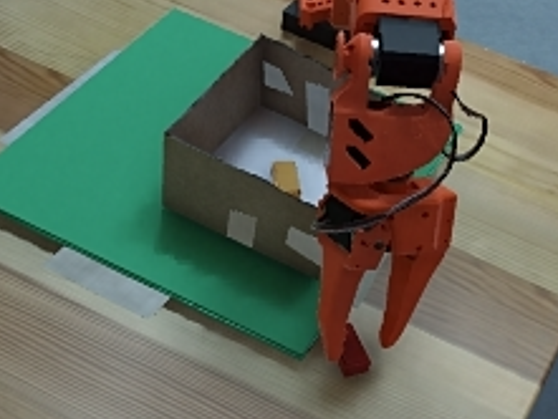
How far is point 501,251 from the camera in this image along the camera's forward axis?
2.180 ft

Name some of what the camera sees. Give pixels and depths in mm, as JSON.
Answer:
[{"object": "green board", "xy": [94, 167], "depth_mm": 677}]

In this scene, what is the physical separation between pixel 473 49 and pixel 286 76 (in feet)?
0.671

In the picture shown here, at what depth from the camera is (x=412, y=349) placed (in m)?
0.599

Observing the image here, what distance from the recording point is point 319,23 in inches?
31.80

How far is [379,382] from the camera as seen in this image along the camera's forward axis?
0.579 metres

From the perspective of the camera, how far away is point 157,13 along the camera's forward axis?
2.722 ft

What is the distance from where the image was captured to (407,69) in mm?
510

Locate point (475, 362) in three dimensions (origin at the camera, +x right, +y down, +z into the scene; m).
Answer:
(0.119, 0.092, 0.595)

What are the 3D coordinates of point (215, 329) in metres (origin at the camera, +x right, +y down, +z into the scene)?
(-0.037, 0.072, 0.599)

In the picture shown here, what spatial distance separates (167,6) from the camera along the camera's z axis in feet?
2.751

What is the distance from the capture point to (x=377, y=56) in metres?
0.509
